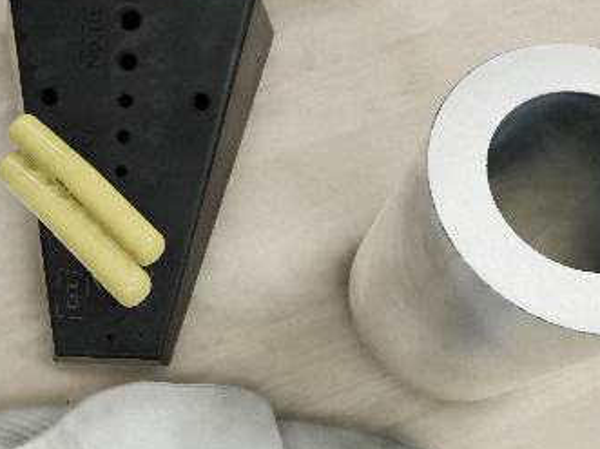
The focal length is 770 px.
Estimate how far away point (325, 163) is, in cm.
41.5
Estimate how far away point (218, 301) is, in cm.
38.6
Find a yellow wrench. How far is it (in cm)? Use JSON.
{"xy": [82, 232], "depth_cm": 27.7}
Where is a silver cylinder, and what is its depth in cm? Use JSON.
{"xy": [570, 219], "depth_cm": 31.8}
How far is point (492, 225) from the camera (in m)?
0.239
